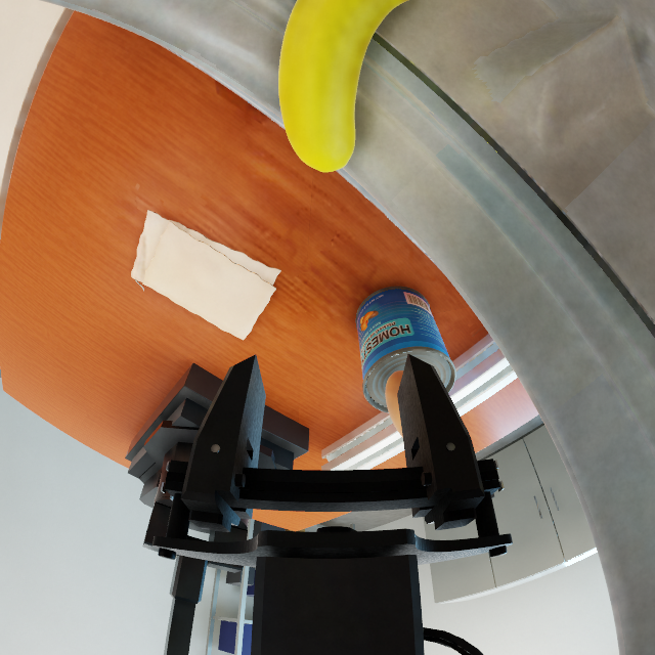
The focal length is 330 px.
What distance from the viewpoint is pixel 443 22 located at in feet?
0.29

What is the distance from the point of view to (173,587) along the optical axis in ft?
0.71

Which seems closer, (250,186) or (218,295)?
(250,186)

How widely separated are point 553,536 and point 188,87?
2.02 m

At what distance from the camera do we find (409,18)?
8.9 centimetres

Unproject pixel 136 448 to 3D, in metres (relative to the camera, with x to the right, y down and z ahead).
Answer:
(-0.257, 0.163, 0.377)

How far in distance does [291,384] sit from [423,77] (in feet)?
0.96

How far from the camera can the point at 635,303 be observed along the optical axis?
87 millimetres

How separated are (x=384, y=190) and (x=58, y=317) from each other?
358 mm

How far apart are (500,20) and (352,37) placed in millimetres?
71

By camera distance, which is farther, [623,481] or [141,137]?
[141,137]

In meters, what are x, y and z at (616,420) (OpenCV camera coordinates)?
(0.102, 0.033, 0.083)

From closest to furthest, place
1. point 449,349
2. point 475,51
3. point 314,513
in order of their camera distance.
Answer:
point 475,51 < point 449,349 < point 314,513

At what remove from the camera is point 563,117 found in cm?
8.6

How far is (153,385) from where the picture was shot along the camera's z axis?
13.57 inches

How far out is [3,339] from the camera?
306 mm

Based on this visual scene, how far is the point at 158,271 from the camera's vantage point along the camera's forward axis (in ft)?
0.82
